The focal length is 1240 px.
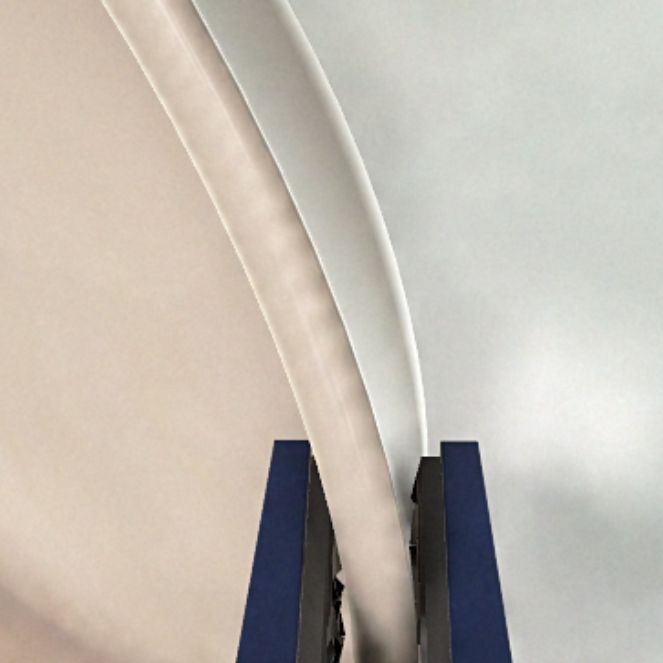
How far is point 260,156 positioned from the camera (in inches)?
3.51

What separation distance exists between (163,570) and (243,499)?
0.107 feet

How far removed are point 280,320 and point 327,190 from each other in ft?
0.061

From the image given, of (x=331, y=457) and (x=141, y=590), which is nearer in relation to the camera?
(x=331, y=457)

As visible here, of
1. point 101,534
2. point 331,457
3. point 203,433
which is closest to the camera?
point 331,457

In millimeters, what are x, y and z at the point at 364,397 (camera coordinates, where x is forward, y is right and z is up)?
(95, 3, -5)

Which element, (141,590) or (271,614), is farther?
(141,590)

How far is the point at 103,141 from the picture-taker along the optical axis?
0.482 feet

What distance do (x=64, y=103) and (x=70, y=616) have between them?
10.8cm

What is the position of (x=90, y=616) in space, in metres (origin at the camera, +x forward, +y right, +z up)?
(0.217, -0.043, -0.050)

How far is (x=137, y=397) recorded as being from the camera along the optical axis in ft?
0.557

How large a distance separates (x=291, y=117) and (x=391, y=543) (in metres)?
0.037

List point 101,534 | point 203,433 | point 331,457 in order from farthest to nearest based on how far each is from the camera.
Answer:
point 101,534 > point 203,433 > point 331,457

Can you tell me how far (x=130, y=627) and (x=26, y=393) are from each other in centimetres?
4.6

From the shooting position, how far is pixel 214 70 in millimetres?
88

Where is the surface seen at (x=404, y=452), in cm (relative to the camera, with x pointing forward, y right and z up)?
(12.0, 0.7, -1.2)

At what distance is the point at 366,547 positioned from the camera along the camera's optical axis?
0.102m

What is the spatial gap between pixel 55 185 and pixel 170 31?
7.4 cm

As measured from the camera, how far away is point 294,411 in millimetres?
148

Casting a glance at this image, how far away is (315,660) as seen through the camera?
0.101m

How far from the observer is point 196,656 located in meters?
0.198

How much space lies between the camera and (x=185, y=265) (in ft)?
0.486
